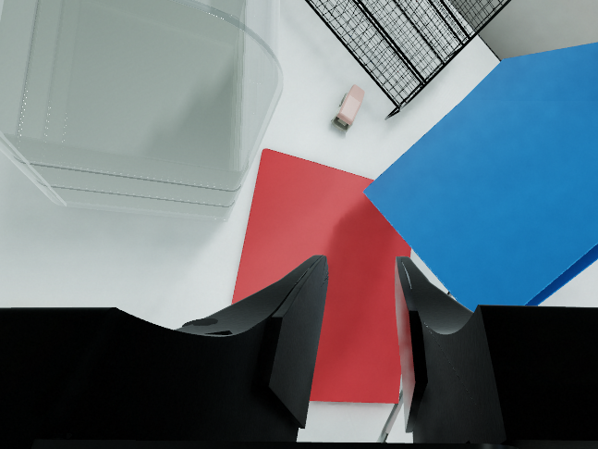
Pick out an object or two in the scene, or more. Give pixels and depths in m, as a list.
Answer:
- pink stapler (348, 116): 0.534 m
- black wire mesh file rack (466, 43): 0.478 m
- blue folder (504, 169): 0.246 m

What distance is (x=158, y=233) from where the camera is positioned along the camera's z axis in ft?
1.516

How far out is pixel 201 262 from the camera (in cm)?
46.5

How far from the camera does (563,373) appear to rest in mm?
27

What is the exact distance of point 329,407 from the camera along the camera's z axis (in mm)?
452

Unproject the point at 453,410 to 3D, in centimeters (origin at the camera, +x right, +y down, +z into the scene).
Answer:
(2.3, 2.8, 4.7)

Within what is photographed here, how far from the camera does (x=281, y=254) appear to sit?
0.482 meters

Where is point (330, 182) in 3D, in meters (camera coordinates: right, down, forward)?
(0.055, -0.056, 0.522)

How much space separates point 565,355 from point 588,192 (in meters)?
0.197

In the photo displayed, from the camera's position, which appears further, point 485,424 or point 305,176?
point 305,176

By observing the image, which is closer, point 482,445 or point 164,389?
point 482,445

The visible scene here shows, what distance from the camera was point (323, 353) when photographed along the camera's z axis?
0.455m

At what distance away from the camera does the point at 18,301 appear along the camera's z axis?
41.6 cm

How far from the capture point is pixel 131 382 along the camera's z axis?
0.143 feet

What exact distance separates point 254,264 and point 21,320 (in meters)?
0.433

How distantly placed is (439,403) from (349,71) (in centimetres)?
60.8

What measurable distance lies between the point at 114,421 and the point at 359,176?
51.5cm

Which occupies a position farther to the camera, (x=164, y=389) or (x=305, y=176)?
(x=305, y=176)
